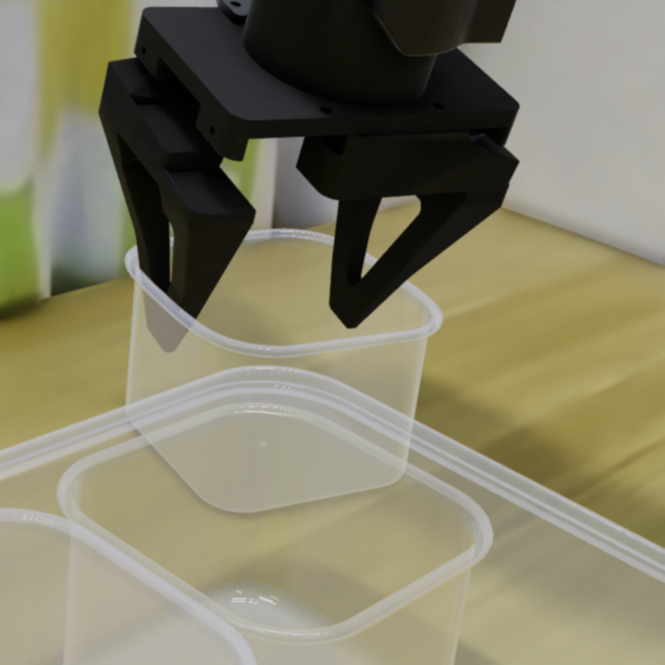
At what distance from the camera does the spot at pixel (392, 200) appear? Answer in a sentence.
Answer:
I'd say 75.2cm.
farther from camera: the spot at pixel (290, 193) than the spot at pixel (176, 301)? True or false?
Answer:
True.
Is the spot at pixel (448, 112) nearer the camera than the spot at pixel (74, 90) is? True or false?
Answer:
True.
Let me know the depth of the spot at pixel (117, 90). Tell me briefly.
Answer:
Around 44.8cm.
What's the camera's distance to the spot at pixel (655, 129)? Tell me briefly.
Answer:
72.6cm from the camera.
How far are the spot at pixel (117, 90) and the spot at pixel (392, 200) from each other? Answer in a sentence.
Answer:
That's roughly 31.8cm.
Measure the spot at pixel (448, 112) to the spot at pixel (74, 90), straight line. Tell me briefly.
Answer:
About 19.0cm, straight-line.
